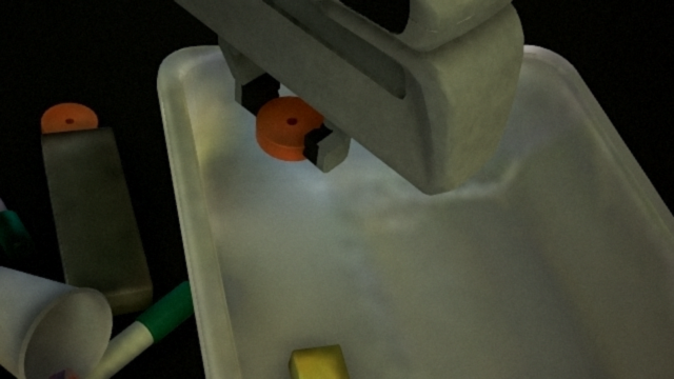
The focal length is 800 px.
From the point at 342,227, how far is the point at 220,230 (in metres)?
0.081

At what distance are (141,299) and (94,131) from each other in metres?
0.127

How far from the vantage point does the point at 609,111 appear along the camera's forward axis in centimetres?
68.1

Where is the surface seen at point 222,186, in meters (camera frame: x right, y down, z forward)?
(-0.075, -0.002, 0.528)

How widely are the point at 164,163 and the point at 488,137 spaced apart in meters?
0.288

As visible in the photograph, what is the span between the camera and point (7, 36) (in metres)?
0.592

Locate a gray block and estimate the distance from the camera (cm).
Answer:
(81, 164), 49.3 cm

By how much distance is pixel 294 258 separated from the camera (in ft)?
1.652

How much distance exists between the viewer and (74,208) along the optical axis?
1.542ft

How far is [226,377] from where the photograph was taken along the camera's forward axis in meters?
0.334

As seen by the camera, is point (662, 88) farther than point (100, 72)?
Yes

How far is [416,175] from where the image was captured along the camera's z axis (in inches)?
12.45

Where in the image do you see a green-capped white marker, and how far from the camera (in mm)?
(108, 364), 418 mm

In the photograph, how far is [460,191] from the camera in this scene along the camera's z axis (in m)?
0.574

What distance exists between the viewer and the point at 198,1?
0.365 metres

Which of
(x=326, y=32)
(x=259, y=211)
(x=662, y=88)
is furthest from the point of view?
(x=662, y=88)

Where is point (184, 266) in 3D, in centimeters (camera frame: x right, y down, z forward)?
(-9.3, 4.7, 48.7)

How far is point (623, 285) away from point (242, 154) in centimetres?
25.1

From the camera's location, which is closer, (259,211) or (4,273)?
(4,273)
